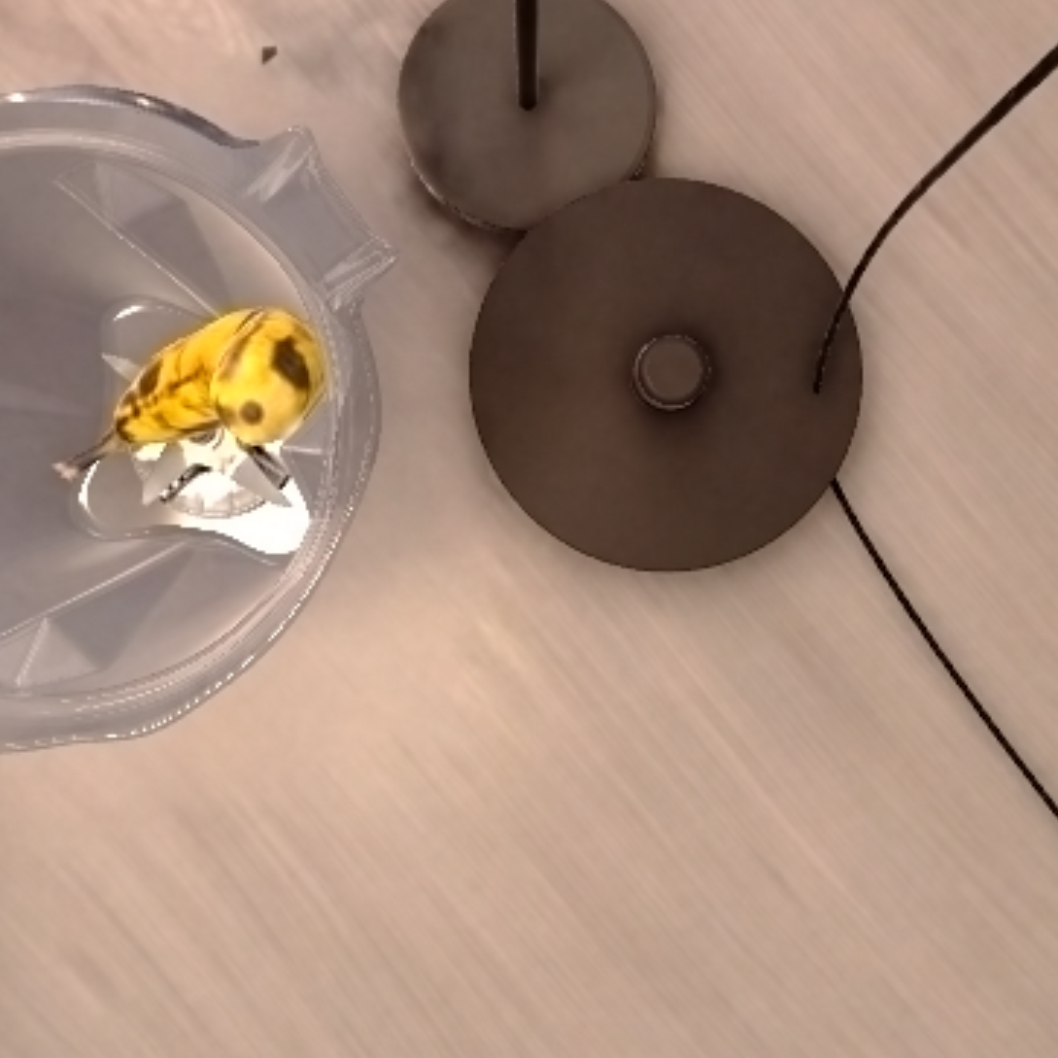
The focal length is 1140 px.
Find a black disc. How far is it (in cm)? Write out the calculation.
Position in the image: (639, 313)
Endpoints: (665, 177), (665, 571)
Size in the image = 571 - 177 = 394 px
Physical size ≈ 17.5 cm
Distance = focal length · physical size / size in the image = 1140 · 17.5 / 394 = 50.6 cm
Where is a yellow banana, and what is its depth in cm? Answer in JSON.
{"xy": [237, 371], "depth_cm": 33.4}
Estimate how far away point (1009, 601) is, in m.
0.531
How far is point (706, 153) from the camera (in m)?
0.529
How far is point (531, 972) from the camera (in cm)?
51.2
